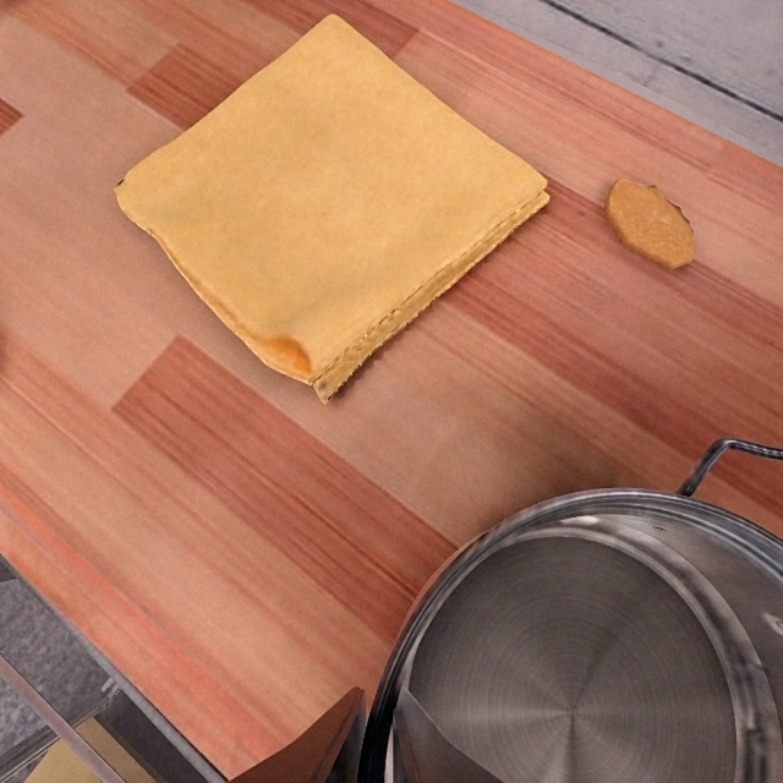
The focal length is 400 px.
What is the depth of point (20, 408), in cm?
12.4
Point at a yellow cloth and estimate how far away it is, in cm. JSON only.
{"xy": [329, 189], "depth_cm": 13.2}
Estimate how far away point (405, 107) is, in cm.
13.9
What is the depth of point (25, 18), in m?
0.16
